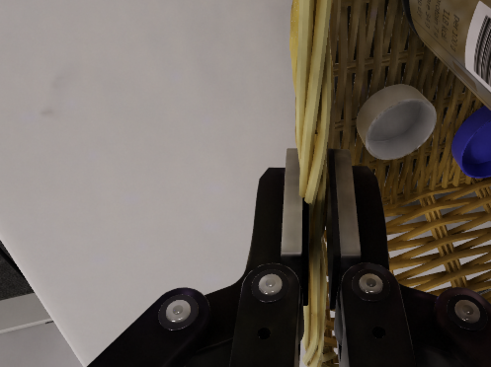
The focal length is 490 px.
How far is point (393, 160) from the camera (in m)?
0.22
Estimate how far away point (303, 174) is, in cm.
11.4
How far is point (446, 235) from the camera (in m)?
0.23
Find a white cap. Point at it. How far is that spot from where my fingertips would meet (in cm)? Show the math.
Where the fingertips would meet: at (316, 171), depth ~ 14.2 cm
White cap: at (390, 113), depth ~ 19.5 cm
Forward = object depth - fingertip depth = 19.5 - 14.2 = 5.3 cm
Right of the fingertips ~ 3.1 cm
Down from the fingertips ~ -1.8 cm
Distance = sqrt(forward**2 + right**2 + down**2) = sqrt(5.3**2 + 3.1**2 + (-1.8)**2) = 6.4 cm
